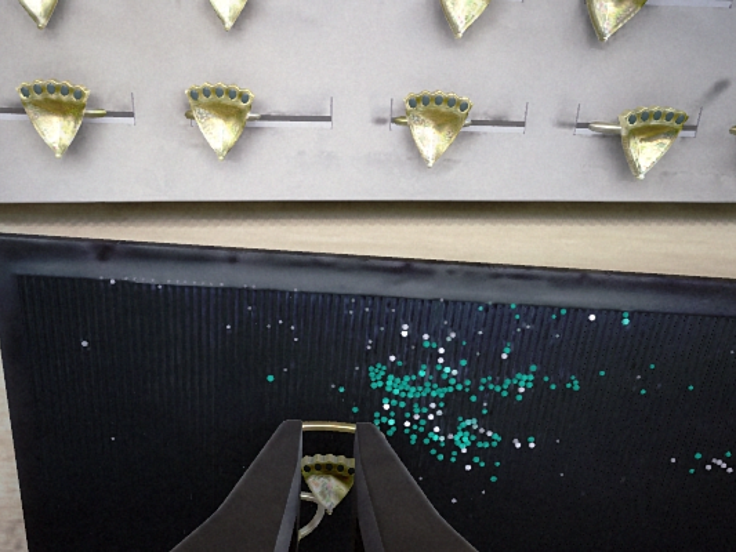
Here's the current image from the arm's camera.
Looking at the spot at pixel <680, 82> and the spot at pixel <401, 358>, the camera sits closer to the spot at pixel <680, 82>.
Looking at the spot at pixel <718, 10> and the spot at pixel <663, 413>, the camera sits closer to the spot at pixel <718, 10>.
Looking at the spot at pixel <65, 400> and the spot at pixel <721, 102>, the camera sits closer to the spot at pixel <721, 102>.
Taking depth into account, the spot at pixel <401, 358> and the spot at pixel <663, 413> are 5.4cm apart.
The camera sees the spot at pixel <529, 276> at a depth of 12.3cm.
